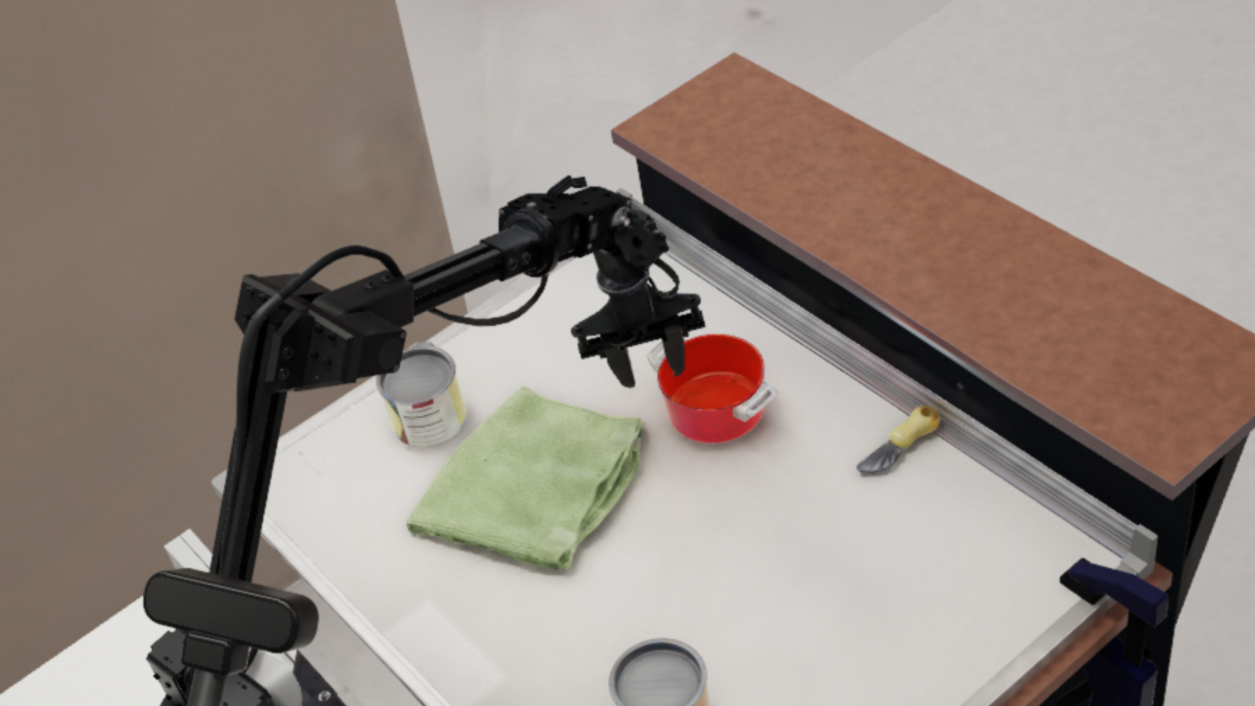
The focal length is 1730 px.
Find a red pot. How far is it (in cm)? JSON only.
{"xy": [731, 364], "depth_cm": 144.8}
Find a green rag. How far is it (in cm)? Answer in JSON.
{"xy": [556, 472], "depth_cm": 138.5}
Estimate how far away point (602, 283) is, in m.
1.293
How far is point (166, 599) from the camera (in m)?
0.882
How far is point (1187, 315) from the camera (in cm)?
130.6
